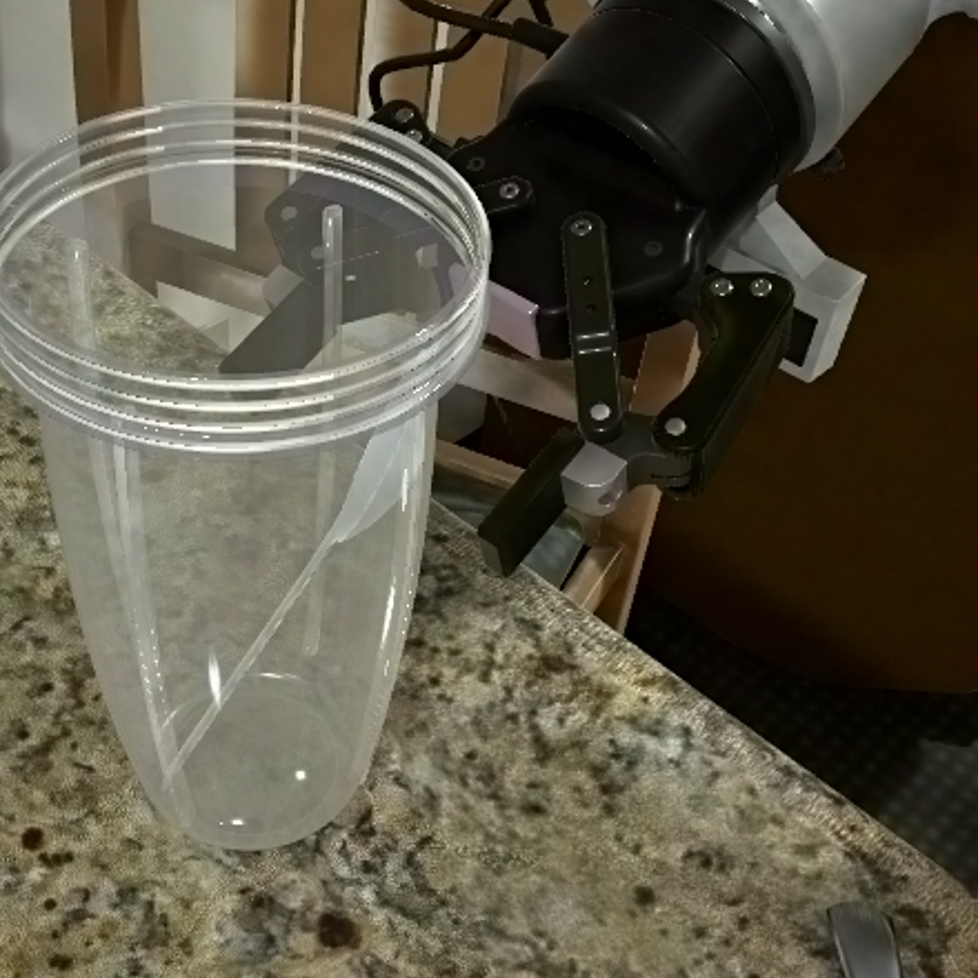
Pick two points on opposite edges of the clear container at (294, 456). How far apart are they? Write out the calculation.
Actual span ≈ 15.9 cm
Opposite edges: (173, 102), (384, 718)
Span in the image = sqrt((384 - 173)^2 + (718 - 102)^2) = 651 px
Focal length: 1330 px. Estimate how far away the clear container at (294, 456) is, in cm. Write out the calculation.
Depth = focal length * actual span / span in the image = 1330 * 15.9 / 651 = 32.5 cm
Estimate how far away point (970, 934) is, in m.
0.38
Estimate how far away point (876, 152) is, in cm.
121.3
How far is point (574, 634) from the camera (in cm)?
44.8
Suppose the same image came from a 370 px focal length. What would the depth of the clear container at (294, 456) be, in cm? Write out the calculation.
Depth = focal length * actual span / span in the image = 370 * 15.9 / 651 = 9.0 cm
